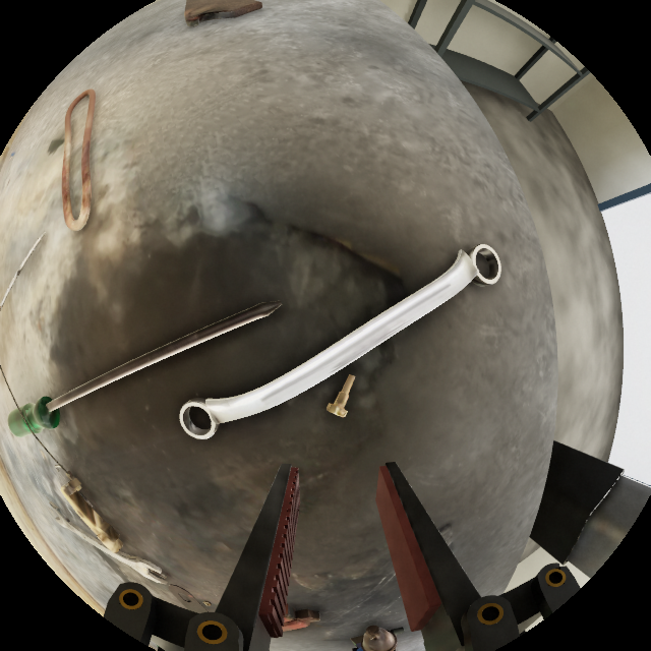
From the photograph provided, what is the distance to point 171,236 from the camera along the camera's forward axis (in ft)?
0.46

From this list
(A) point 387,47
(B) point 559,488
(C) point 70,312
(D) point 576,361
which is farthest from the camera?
(D) point 576,361

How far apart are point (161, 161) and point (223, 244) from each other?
3.99 inches

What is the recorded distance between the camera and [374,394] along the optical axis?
6.00 inches

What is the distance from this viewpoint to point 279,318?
0.483 ft

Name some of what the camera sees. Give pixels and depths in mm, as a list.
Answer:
- long screwdriver [109, 376]: 122 mm
- silver ring spanner [257, 403]: 130 mm
- small brass fitting [338, 410]: 137 mm

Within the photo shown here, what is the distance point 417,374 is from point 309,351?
72 millimetres

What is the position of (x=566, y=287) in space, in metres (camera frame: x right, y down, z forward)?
(1.476, -0.234, 1.038)

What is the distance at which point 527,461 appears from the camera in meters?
0.17

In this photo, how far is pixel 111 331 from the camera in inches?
5.32

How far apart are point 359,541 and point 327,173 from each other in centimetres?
28.0

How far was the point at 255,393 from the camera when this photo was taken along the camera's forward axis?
13.1cm

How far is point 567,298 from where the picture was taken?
3.404ft

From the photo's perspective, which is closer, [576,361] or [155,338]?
[155,338]

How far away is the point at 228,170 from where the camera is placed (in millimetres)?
145

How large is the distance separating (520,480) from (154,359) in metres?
0.33

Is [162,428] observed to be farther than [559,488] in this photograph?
No

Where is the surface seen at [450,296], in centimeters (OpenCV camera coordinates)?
(7.6, -1.8, 14.2)
